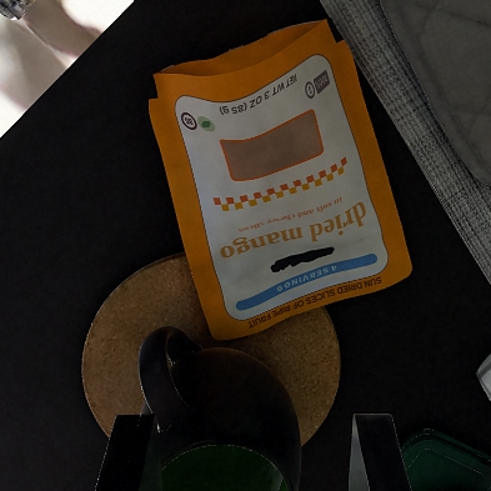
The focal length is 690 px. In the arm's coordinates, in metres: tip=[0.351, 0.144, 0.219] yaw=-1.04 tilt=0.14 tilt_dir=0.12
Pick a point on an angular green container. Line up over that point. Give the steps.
Angular green container: pixel (432, 451)
Going straight down, the gripper lands at: (232, 121)
Offset right in the picture ~ 0.148 m
Offset up in the picture ~ -0.269 m
Picture right, in the arm's axes = (cos(yaw), sin(yaw)) = (cos(-1.04), sin(-1.04)) = (0.506, -0.862)
Picture up, in the arm's axes = (-sin(yaw), cos(yaw)) = (0.862, 0.506)
Move = offset right * picture right + offset up * picture up = 0.148 * (0.506, -0.862) + (-0.269) * (0.862, 0.506) = (-0.157, -0.264) m
Goal = tip + move = (0.351, 0.144) + (-0.157, -0.264) = (0.194, -0.120) m
Distance to move = sqrt((-0.157)**2 + (-0.264)**2) = 0.307 m
Lined up to begin with (within 0.02 m)? 0.307 >= 0.02, so no
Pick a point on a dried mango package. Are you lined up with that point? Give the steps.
Dried mango package: pixel (310, 144)
Going straight down, the gripper lands at: (232, 121)
Offset right in the picture ~ 0.047 m
Offset up in the picture ~ -0.017 m
Picture right, in the arm's axes = (cos(yaw), sin(yaw)) = (cos(-1.04), sin(-1.04)) = (0.506, -0.862)
Picture up, in the arm's axes = (-sin(yaw), cos(yaw)) = (0.862, 0.506)
Move = offset right * picture right + offset up * picture up = 0.047 * (0.506, -0.862) + (-0.017) * (0.862, 0.506) = (0.009, -0.049) m
Goal = tip + move = (0.351, 0.144) + (0.009, -0.049) = (0.360, 0.095) m
Distance to move = sqrt(0.009**2 + (-0.049)**2) = 0.050 m
Lined up (within 0.02 m)? 0.050 >= 0.02, so no
